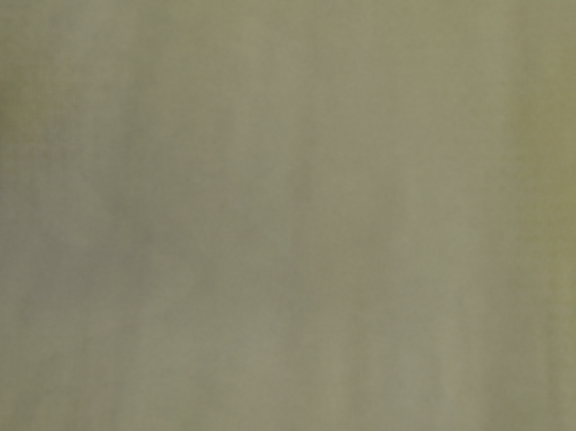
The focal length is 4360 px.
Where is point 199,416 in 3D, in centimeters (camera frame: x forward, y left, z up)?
(82.2, 1.7, -3.8)

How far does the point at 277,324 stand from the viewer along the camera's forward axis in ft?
2.751

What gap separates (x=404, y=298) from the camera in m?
0.845

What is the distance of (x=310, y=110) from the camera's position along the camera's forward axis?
0.878 m

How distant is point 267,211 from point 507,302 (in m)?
0.051

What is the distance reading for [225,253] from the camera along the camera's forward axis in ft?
2.789

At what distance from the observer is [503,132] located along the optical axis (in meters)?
0.878

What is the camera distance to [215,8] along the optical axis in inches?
35.27

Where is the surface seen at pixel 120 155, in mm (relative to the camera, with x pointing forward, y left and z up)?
(866, 33, 12)

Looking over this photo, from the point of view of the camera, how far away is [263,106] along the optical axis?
878mm

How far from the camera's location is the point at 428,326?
0.841 m

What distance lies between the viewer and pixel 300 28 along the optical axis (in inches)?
35.18

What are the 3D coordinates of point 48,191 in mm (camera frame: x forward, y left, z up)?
(858, 47, 5)

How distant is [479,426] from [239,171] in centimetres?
7.8

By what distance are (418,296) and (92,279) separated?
0.063 metres
